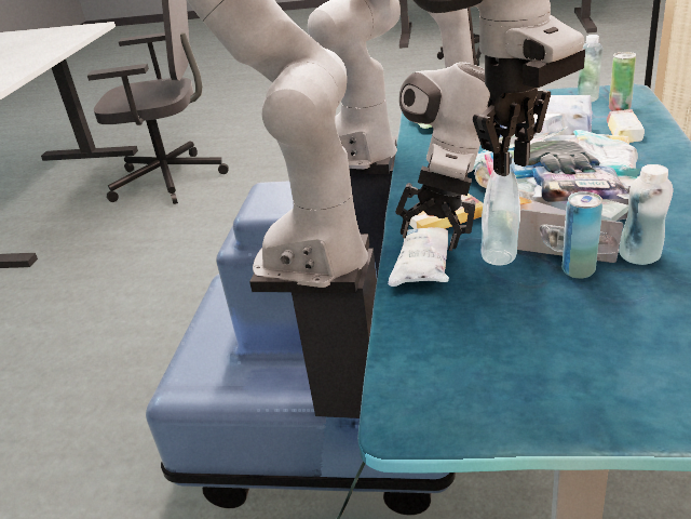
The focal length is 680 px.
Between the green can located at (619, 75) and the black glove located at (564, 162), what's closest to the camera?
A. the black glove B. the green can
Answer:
A
